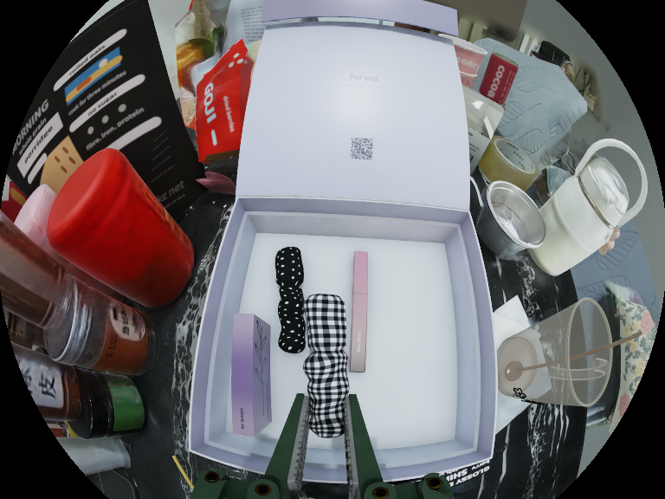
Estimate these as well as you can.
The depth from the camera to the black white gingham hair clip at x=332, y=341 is 13.4 centimetres.
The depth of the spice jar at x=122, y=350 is 13.4 centimetres.
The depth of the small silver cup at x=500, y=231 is 20.1 centimetres.
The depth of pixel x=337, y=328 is 13.9 centimetres.
